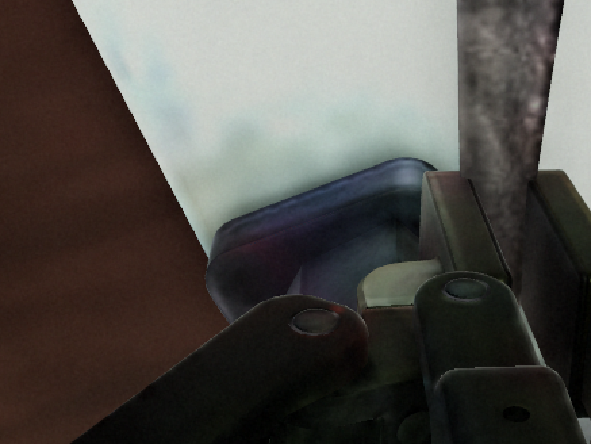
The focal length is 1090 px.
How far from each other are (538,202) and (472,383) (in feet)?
0.196

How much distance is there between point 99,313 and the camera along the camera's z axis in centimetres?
29.4

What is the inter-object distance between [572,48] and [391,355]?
0.130 m

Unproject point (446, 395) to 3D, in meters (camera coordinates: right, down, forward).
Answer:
(0.014, 0.016, 0.101)

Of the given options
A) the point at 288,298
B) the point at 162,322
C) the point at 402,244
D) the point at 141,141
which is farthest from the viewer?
the point at 162,322

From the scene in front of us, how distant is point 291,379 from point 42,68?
0.531 feet

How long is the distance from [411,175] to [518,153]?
0.085 meters

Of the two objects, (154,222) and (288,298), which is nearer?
(288,298)

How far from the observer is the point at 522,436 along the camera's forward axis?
0.307ft

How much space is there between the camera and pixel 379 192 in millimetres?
242

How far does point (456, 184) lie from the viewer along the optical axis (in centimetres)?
16.0

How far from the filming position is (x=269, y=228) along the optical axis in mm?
252

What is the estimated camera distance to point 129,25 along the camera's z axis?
0.781 feet

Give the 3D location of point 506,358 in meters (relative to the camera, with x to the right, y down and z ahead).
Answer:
(0.022, 0.014, 0.113)

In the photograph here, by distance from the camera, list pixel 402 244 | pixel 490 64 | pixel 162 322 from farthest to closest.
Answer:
pixel 162 322, pixel 402 244, pixel 490 64

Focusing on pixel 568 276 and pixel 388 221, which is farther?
pixel 388 221

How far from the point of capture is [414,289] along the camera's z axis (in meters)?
0.138

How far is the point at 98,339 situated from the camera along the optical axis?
0.299m

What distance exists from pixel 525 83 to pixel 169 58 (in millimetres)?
108

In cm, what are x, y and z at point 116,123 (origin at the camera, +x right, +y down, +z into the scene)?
(-4.2, -2.3, 26.1)

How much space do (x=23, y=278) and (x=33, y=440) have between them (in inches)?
2.39

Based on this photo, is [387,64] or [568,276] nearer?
[568,276]

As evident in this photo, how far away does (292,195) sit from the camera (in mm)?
260
